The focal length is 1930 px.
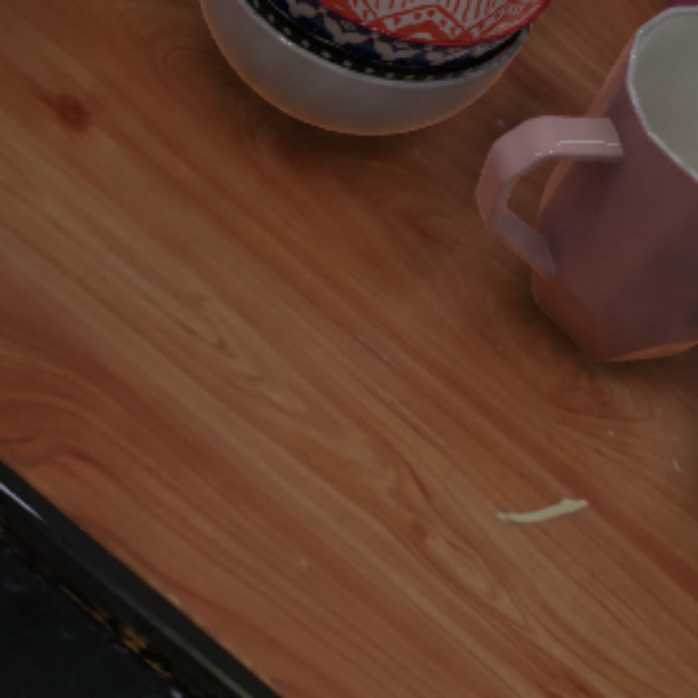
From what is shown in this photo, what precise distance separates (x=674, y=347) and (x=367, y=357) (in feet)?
0.342

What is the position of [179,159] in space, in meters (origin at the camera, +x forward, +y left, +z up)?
(0.661, 0.058, 0.065)

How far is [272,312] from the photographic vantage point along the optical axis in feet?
2.096

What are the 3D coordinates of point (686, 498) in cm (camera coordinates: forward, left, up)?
(65.1, -11.4, -5.0)

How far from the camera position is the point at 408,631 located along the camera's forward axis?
592 millimetres

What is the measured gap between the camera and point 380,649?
58.6 centimetres

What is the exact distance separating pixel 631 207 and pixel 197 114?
0.543 ft

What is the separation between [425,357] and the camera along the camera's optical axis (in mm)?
648

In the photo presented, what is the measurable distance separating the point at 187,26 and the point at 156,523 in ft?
0.656

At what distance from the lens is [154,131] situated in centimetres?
66.4

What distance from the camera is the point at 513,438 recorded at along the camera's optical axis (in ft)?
2.106

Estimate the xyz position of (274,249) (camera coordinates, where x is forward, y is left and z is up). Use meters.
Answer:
(0.653, 0.025, 0.034)

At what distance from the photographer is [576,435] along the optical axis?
2.134 ft

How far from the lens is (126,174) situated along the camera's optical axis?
65.0 cm

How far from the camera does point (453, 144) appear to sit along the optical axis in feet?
2.306
